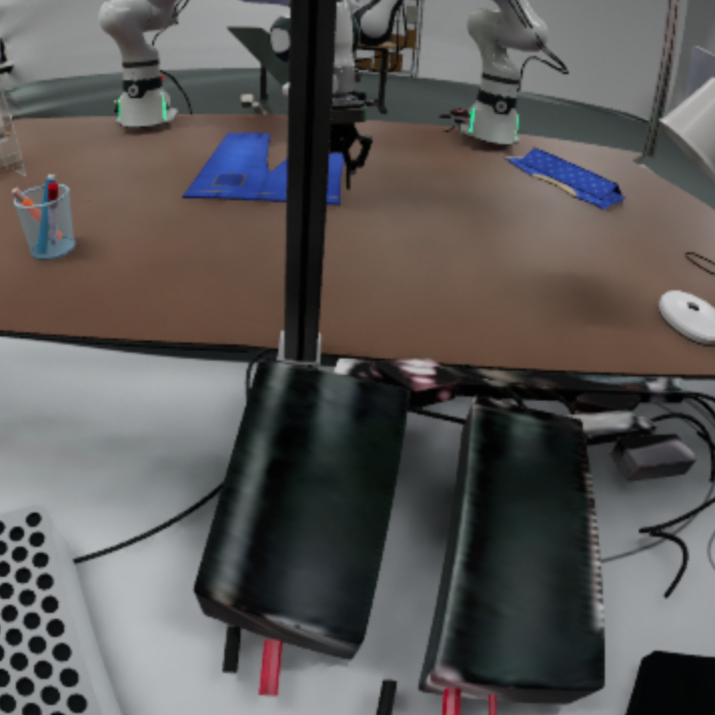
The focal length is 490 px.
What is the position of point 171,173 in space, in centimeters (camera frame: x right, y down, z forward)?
(-40.5, -39.9, 95.3)

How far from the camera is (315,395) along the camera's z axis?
43.6 cm

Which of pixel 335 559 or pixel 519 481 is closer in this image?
pixel 335 559

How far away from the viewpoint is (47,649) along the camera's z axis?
0.737 feet

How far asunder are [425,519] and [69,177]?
40.50 inches

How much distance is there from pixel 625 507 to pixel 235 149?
1098 millimetres

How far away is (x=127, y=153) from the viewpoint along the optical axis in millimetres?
1052

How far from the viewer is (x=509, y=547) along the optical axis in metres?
0.34

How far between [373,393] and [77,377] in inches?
12.71

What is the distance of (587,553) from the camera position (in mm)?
331

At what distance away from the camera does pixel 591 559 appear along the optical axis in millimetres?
327

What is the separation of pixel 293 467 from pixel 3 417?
31.9cm

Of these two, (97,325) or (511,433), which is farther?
(97,325)

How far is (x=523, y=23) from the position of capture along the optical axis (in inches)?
40.11

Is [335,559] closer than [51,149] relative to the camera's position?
Yes

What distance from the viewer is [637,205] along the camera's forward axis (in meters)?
1.09

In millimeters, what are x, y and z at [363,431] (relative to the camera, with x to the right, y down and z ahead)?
(6, 63, 410)
